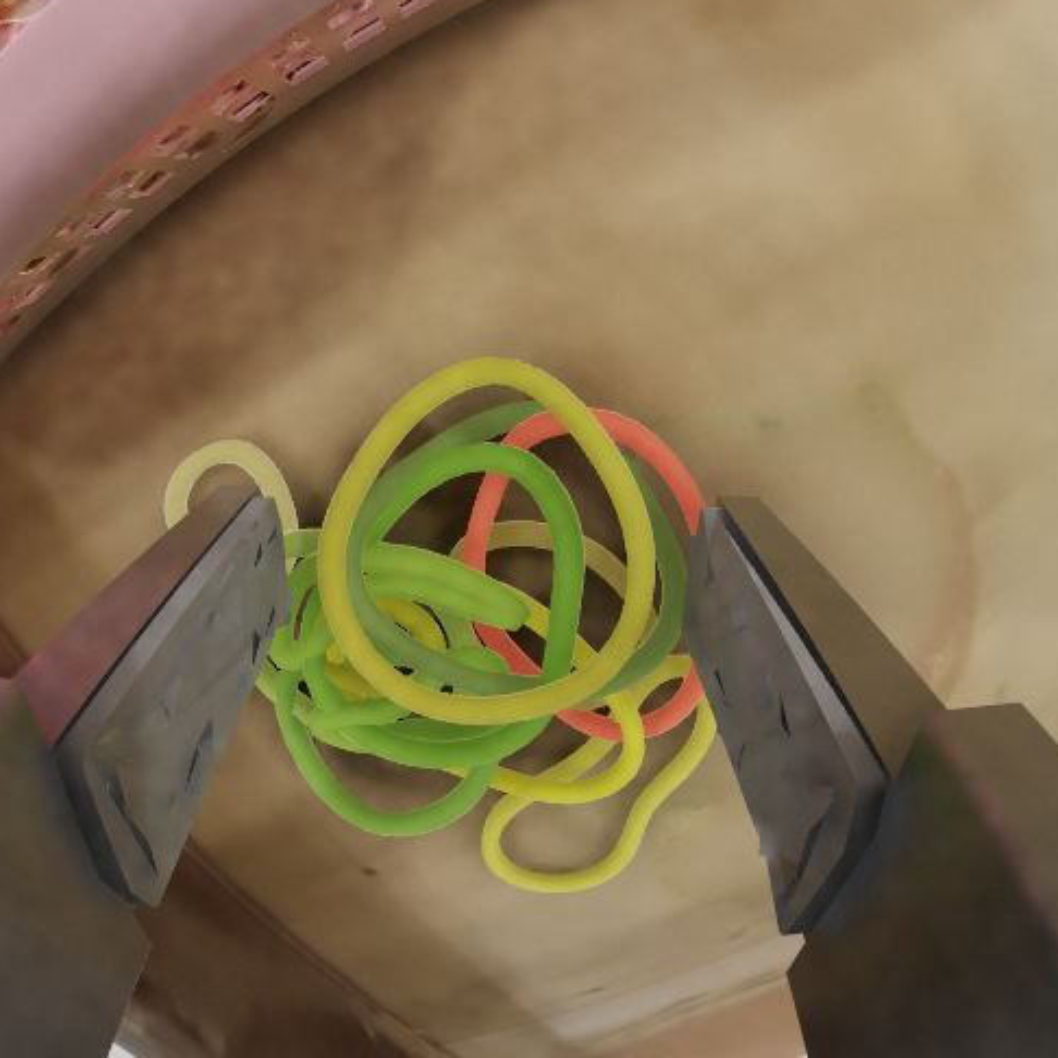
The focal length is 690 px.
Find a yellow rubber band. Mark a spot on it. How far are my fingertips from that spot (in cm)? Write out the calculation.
Where the fingertips would meet: pixel (485, 565), depth: about 7.0 cm
Yellow rubber band: pixel (610, 469), depth: about 6.1 cm
Ahead = object depth - fingertip depth = 6.1 - 7.0 = -0.9 cm
Right of the fingertips: about 1.1 cm
Down from the fingertips: about -0.9 cm
Total distance = sqrt(ahead^2 + right^2 + down^2) = sqrt((-0.9)^2 + 1.1^2 + (-0.9)^2) = 1.7 cm
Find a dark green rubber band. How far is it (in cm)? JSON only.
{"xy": [414, 651], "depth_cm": 7.6}
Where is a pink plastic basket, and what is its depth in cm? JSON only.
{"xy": [5, 181], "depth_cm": 2.5}
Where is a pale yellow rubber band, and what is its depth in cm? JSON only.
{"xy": [229, 453], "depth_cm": 7.7}
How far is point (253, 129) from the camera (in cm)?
6.2
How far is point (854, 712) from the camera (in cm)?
3.6
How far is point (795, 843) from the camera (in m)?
0.038
